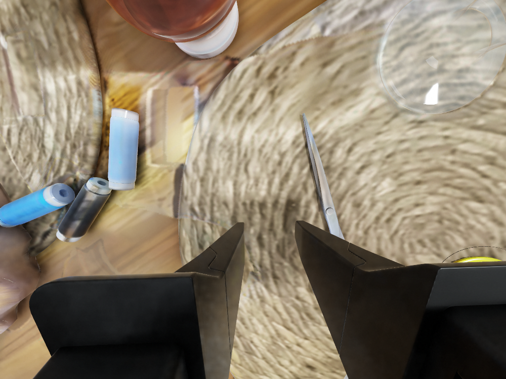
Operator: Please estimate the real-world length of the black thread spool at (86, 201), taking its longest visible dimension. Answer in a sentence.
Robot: At its longest, the black thread spool at (86, 201) measures roughly 55 millimetres.
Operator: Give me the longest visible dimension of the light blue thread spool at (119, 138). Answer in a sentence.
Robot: The true length of the light blue thread spool at (119, 138), not its pixel size, is 55 millimetres.
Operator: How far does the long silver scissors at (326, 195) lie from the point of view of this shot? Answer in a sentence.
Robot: Seen from the camera, the long silver scissors at (326, 195) lies at a depth of 130 millimetres.
